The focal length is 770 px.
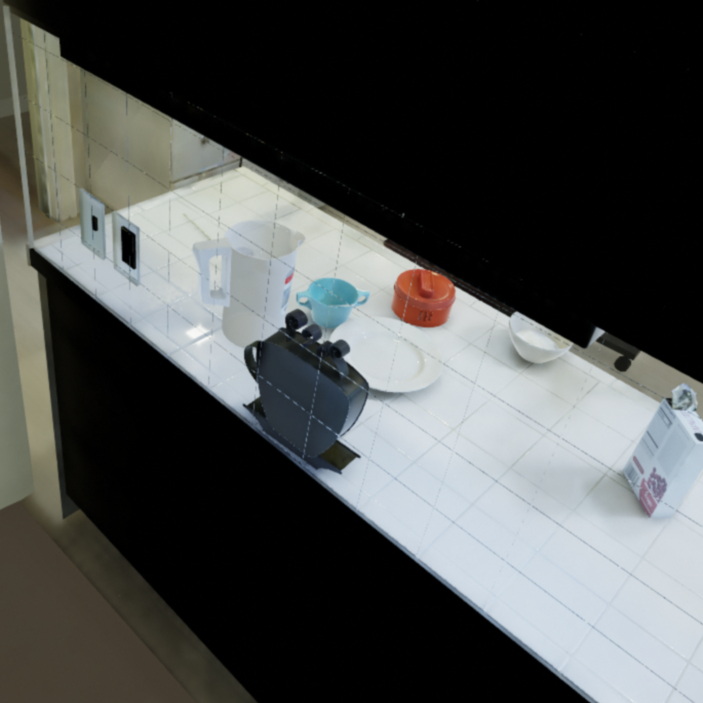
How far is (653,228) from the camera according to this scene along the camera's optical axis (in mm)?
698

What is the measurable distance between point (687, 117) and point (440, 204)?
264 millimetres

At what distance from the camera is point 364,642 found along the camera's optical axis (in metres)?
1.358

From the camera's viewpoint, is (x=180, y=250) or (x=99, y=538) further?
(x=99, y=538)

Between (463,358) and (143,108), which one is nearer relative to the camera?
(463,358)

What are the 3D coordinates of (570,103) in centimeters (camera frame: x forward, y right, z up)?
(69.5, 19.5, 22.3)

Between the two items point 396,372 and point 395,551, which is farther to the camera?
point 396,372

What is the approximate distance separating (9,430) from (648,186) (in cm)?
178.2

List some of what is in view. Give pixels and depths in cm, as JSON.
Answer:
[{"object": "black clock", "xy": [330, 399], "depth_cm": 111.3}, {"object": "granulated sugar box", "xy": [672, 427], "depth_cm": 120.0}, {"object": "red lidded container", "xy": [440, 295], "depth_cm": 153.9}]

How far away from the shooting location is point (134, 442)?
5.459ft

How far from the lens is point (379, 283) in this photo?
1.638 metres

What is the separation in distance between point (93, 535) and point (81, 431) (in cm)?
42.8

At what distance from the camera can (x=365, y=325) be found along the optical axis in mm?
1485

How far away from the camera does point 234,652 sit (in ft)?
5.731

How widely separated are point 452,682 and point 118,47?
108.3cm

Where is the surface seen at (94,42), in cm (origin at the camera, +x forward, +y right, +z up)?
(111.6, -38.9, 46.9)

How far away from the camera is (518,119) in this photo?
73.3 centimetres

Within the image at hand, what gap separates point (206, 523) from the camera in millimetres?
1585
